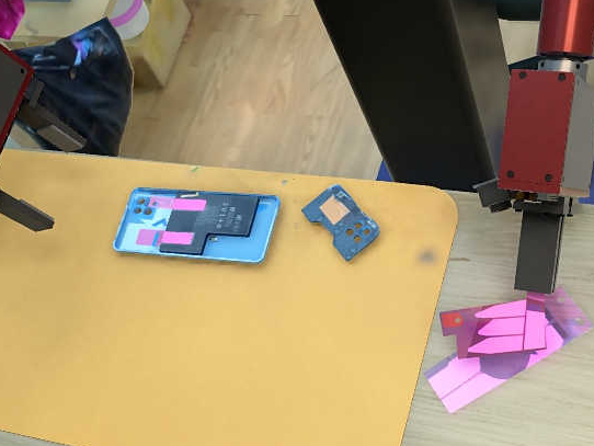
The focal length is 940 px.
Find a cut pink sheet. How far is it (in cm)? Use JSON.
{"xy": [498, 335], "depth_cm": 74.5}
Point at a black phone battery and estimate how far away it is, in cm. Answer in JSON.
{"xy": [195, 219], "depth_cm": 90.2}
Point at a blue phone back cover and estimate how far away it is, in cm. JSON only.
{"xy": [232, 251], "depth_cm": 87.9}
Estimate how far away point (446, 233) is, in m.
0.828
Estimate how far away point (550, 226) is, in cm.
71.1
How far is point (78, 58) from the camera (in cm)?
154.4
